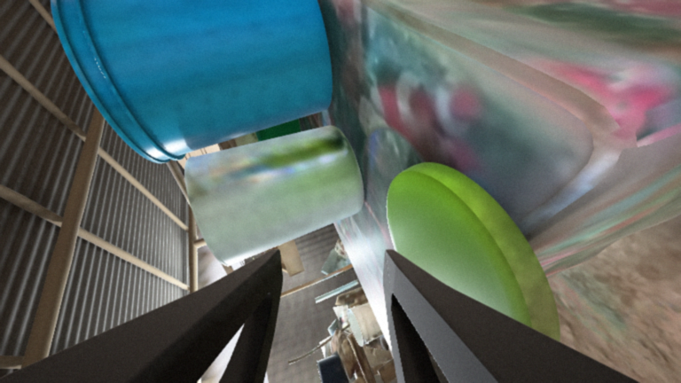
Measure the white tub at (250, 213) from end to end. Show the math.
Physical span: about 17.2 cm
Endpoints: (194, 216), (357, 162)
Apparent span = sqrt((357 - 194)^2 + (216 - 162)^2) = 172 px
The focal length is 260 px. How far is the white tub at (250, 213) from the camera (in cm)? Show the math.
Depth = focal length * physical span / apparent span = 260 * 17.2 / 172 = 26.0 cm
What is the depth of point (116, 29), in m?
0.213
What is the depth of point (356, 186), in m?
0.295
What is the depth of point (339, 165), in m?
0.286
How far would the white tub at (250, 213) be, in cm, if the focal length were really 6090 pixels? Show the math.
Depth = focal length * physical span / apparent span = 6090 * 17.2 / 172 = 609.0 cm
